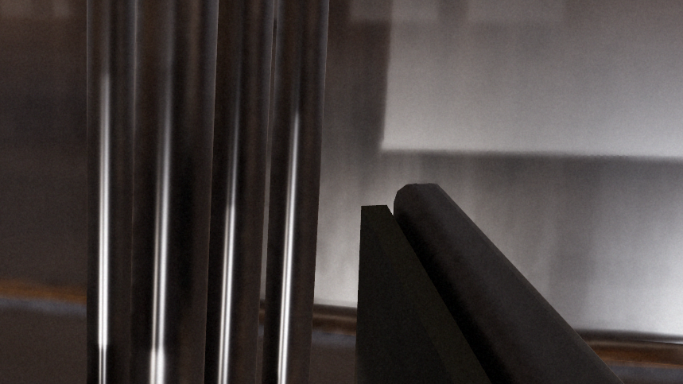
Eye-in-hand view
> How big is the sideways gap from the hand to the dish rack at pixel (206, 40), and which way?
0.2 inches to the right
> Side offset from my fingertips to the spot at pixel (206, 353)?
0.2 inches to the right
> How far forward along the approach axis does the spot at pixel (206, 353) sit relative to the gripper's fingertips?
(1) 0.8 inches
(2) 1.2 inches
2
